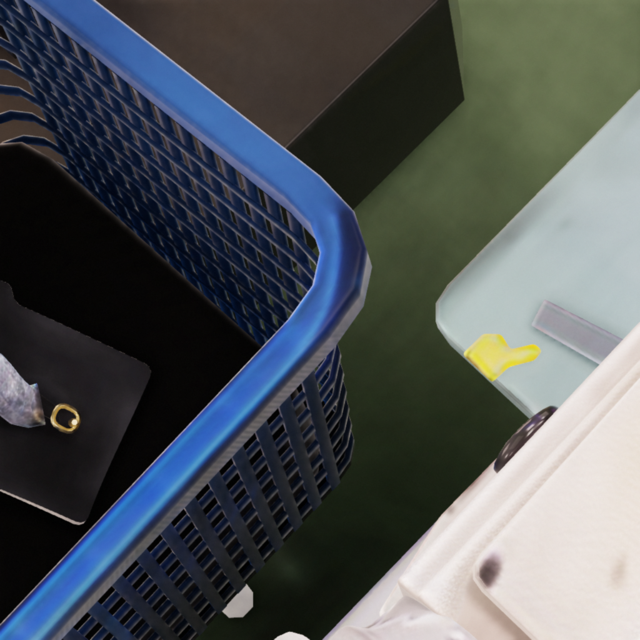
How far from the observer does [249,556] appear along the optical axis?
1.376 metres

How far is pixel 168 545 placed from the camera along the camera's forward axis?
120.8 centimetres

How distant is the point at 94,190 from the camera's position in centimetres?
150.5

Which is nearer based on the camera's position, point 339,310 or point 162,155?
point 339,310

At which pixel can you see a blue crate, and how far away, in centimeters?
[309, 202], 113.2 centimeters

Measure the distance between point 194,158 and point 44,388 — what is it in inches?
7.51

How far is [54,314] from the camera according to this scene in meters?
1.346

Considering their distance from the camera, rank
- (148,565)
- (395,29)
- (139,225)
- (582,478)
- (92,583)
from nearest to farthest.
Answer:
(582,478), (92,583), (148,565), (139,225), (395,29)

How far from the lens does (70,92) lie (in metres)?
1.334

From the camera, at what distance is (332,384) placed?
49.92 inches

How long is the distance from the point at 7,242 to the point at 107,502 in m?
0.214

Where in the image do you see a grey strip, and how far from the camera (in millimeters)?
(562, 321), 1067 millimeters

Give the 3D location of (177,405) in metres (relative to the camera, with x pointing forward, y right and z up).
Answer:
(1.306, -0.097, -0.058)

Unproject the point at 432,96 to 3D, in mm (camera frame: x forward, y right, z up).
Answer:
(1882, 111, 220)

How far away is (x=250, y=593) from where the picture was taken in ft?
5.971

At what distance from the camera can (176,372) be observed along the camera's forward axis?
51.80 inches

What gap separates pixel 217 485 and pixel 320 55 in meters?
0.656

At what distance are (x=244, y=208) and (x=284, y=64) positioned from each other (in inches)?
21.17

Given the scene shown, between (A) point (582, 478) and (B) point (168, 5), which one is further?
(B) point (168, 5)
